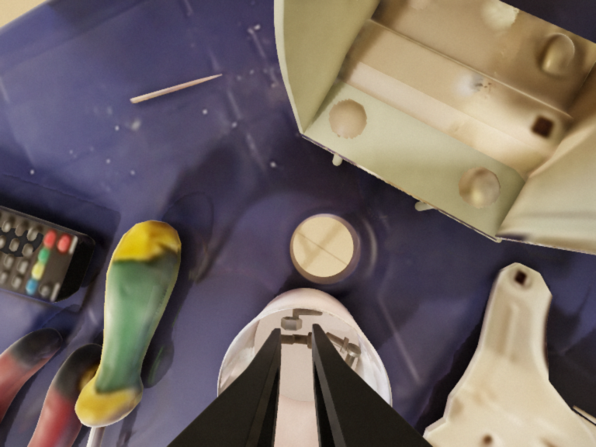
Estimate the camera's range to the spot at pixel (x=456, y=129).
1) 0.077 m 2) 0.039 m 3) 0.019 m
1) 0.077 m
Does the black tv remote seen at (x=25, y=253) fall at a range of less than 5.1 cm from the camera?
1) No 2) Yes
1) No
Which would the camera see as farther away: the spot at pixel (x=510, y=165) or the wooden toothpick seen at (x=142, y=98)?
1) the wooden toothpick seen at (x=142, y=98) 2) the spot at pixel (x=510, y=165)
1) the wooden toothpick seen at (x=142, y=98)
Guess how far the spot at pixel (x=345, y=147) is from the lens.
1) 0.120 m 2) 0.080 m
2) 0.080 m
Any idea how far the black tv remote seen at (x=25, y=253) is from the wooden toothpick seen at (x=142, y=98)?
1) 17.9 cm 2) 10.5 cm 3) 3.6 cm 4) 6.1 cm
2) 10.5 cm
